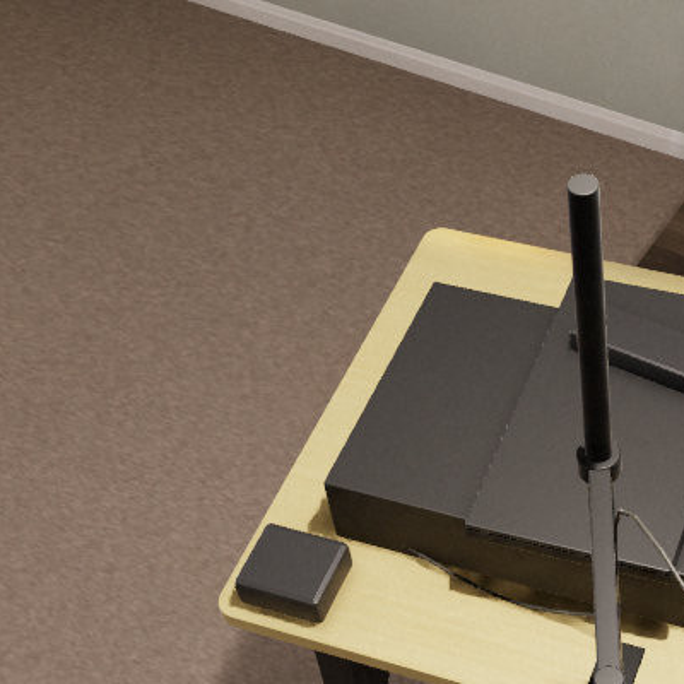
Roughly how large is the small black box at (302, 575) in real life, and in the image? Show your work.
Real span ≈ 11.5 cm
Edge pixels: (246, 559), (341, 586)
Span in pixels = √((341 - 246)² + (586 - 559)²) = 99 px
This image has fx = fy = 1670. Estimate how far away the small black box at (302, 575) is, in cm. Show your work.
Distance from the camera = focal length · real span / span in pixels = 1670 · 11.5 / 99 = 194.0 cm
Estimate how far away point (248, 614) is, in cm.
194.4
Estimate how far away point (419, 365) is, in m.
2.050
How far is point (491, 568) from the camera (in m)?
1.938
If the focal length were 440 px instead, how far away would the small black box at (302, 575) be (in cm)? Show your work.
Distance from the camera = focal length · real span / span in pixels = 440 · 11.5 / 99 = 51.1 cm
